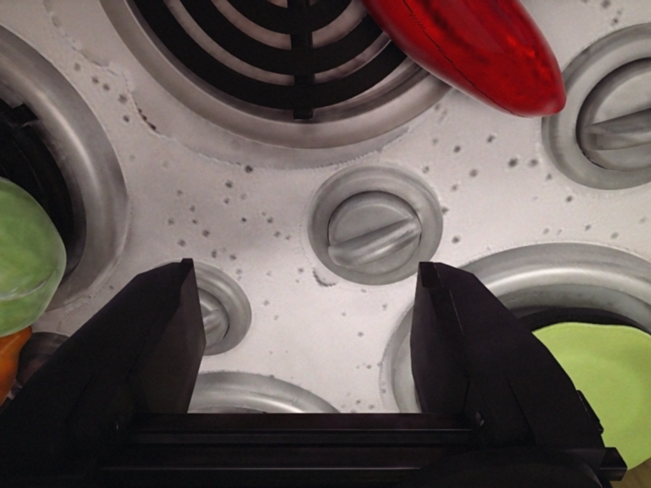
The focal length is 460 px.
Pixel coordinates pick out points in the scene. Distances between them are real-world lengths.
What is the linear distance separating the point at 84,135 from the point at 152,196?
34 mm

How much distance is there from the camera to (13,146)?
0.558 ft

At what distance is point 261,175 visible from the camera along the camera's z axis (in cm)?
18.0

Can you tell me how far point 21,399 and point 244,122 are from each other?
110mm

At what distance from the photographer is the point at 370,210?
0.169 metres

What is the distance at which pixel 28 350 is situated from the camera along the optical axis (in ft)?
0.773

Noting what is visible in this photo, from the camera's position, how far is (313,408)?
9.20 inches

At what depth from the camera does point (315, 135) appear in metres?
0.156

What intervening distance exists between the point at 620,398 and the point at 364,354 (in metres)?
0.111

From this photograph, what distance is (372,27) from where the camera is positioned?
134mm

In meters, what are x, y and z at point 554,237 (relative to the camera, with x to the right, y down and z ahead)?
(0.091, -0.002, 0.181)

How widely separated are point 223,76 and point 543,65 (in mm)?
94

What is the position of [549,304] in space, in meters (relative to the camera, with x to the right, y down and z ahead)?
(0.095, 0.026, 0.192)

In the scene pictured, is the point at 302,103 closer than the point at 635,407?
Yes

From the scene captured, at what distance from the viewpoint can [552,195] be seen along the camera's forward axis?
0.565ft

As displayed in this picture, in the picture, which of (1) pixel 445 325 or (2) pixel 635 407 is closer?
(1) pixel 445 325

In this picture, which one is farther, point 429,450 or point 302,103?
point 302,103
